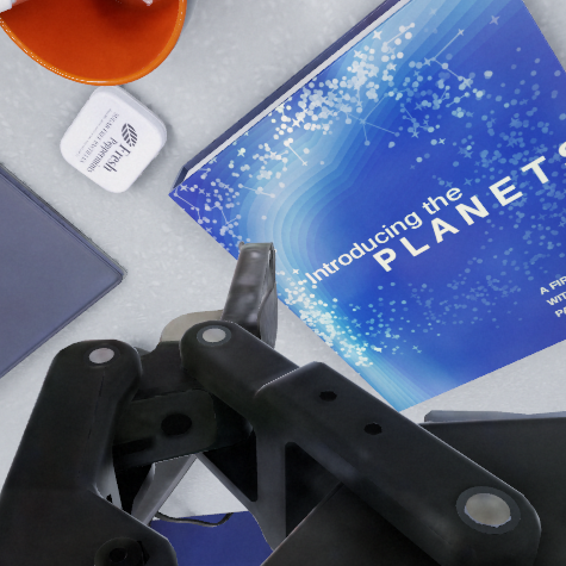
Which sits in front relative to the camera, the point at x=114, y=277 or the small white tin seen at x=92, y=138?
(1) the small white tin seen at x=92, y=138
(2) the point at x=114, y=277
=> 1
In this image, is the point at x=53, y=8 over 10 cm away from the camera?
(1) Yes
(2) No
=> 1
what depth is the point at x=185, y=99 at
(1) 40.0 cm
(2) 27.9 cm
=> 1
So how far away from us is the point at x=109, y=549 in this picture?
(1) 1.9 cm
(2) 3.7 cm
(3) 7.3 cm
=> 3
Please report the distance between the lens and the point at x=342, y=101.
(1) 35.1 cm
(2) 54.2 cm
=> 1
